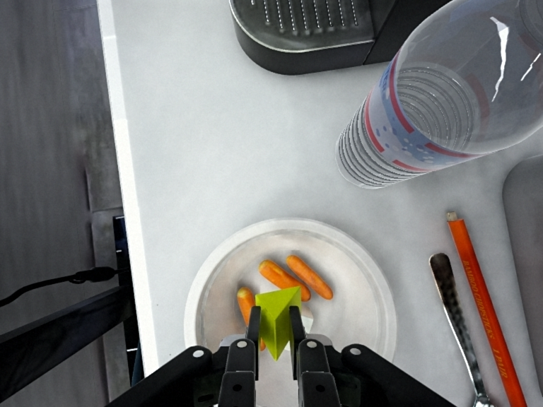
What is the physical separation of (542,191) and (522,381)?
17.3cm

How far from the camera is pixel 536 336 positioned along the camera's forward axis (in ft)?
0.770

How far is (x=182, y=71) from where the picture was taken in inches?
10.52

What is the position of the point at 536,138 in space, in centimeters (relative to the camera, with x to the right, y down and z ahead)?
(25.6, -6.3, 25.7)

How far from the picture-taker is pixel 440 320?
9.70 inches

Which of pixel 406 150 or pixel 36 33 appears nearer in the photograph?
pixel 406 150

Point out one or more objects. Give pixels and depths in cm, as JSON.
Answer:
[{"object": "metal spoon", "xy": [441, 270], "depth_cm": 24.6}, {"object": "orange utensil packet", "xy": [490, 315], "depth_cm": 23.1}, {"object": "baby carrot", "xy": [269, 268], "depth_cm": 23.4}]

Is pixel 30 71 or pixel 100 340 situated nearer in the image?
pixel 100 340

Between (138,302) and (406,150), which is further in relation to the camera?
(138,302)

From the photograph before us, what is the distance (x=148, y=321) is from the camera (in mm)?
251

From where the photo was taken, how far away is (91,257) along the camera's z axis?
3.637ft

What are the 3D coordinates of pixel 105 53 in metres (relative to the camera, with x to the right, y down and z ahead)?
(-0.168, -0.152, 0.270)

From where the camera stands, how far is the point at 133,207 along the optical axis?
0.848 ft

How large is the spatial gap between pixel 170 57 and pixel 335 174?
0.204 m

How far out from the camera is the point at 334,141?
260mm

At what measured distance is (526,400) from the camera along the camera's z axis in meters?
0.240

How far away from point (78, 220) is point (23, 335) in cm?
69.1

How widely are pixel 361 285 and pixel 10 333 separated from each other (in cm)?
72.1
